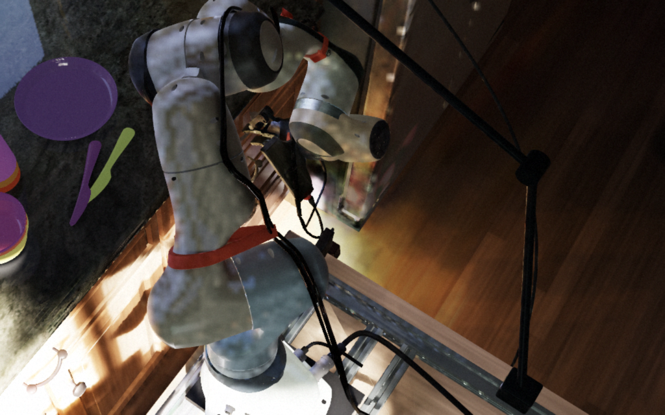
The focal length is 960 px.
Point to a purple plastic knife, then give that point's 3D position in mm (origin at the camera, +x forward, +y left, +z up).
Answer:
[93, 153], at (1736, 430, 98)

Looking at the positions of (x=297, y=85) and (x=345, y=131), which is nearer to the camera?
(x=345, y=131)

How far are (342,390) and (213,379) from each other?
232 millimetres

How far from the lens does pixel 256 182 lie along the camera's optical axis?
7.510ft

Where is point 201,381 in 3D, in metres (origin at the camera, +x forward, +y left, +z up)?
(1.608, 0.218, -0.291)

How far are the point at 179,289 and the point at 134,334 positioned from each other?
850mm

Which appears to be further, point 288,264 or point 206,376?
point 206,376

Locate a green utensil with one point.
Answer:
(104, 176)

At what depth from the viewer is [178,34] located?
129.3cm

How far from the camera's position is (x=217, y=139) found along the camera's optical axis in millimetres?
1240

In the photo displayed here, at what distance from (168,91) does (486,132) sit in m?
0.536

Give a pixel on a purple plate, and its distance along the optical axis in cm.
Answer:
[39, 102], 179.0 cm

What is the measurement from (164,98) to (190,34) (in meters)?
0.107

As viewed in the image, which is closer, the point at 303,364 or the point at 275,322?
the point at 275,322

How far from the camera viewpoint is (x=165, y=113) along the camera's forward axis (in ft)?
4.042

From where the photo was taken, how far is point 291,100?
86.37 inches

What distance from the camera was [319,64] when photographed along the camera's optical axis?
165.8 centimetres

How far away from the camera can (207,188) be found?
4.081 ft

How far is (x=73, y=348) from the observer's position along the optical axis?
1.789 metres

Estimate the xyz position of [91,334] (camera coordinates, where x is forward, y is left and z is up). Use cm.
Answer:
(182.5, 45.7, -24.0)
